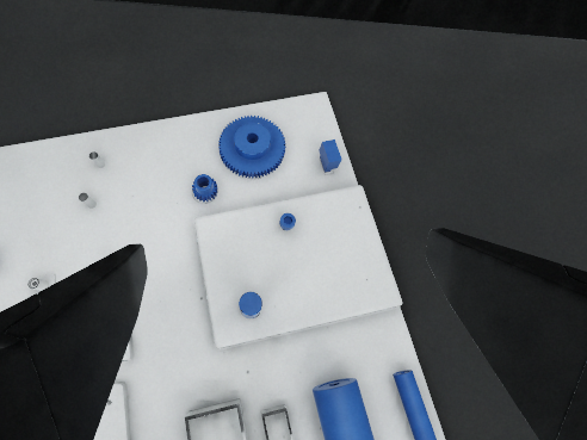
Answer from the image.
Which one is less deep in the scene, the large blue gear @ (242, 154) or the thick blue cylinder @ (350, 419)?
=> thick blue cylinder
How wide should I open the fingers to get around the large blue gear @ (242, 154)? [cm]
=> 6.3
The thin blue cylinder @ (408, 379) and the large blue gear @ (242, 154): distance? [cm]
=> 22.2
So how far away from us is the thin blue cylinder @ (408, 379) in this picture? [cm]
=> 26.8
